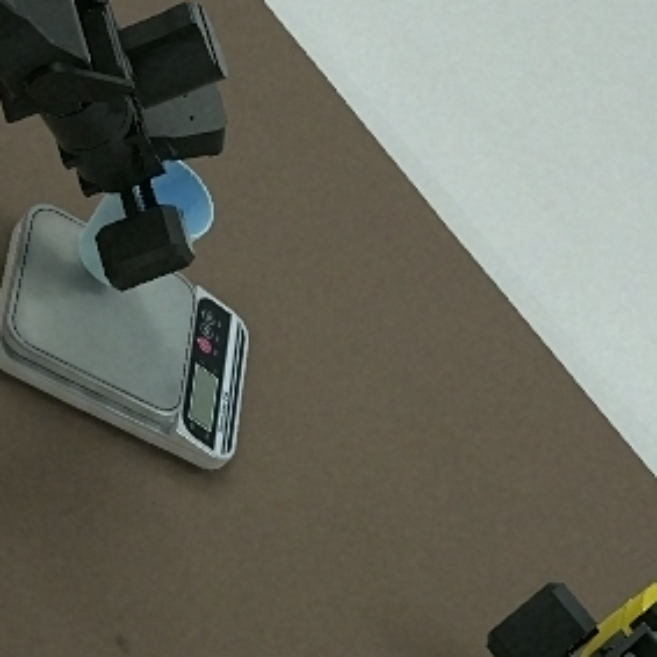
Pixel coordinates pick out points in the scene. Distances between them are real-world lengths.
the point at (x=240, y=282) → the point at (x=444, y=184) length: 1.0 feet
the point at (x=103, y=96) compared to the point at (x=226, y=8), nearer: the point at (x=103, y=96)
the point at (x=154, y=237) depth (from camera): 8.1 feet
depth of the point at (x=444, y=184): 9.8 feet
dist the point at (x=233, y=261) to the point at (x=103, y=96): 1.4 feet
